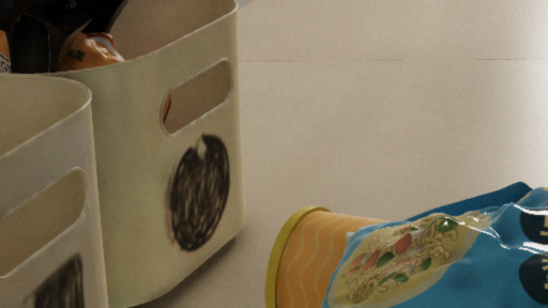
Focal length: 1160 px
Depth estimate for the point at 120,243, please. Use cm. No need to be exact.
62 centimeters.
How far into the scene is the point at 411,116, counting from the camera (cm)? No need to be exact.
92 centimeters.
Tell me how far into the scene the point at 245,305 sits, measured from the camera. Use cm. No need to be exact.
64 centimeters.
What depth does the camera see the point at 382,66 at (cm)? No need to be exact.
106 centimeters.
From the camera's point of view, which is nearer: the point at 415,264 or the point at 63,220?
The point at 415,264.
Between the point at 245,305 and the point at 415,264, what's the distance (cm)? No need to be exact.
25 centimeters.
